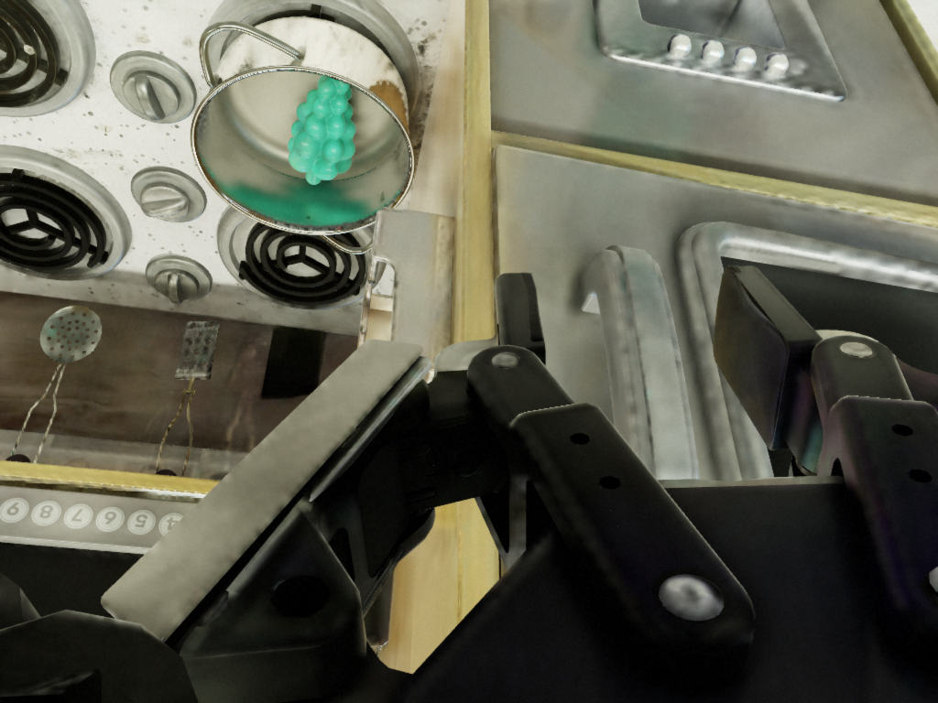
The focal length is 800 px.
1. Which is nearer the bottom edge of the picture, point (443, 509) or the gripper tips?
Point (443, 509)
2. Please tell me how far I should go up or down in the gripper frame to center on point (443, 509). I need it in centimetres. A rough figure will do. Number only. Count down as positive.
10
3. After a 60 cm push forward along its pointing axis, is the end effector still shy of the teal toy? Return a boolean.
False
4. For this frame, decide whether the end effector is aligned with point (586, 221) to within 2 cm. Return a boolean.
False
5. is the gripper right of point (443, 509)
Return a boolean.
True
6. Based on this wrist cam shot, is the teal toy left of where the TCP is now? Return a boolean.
True
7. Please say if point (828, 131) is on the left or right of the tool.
right
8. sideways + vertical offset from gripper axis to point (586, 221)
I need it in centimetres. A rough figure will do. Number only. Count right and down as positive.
[1, 3]
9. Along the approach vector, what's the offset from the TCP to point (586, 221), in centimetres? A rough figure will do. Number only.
14
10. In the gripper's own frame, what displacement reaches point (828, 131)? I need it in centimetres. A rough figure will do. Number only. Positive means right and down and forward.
[15, 2, 25]
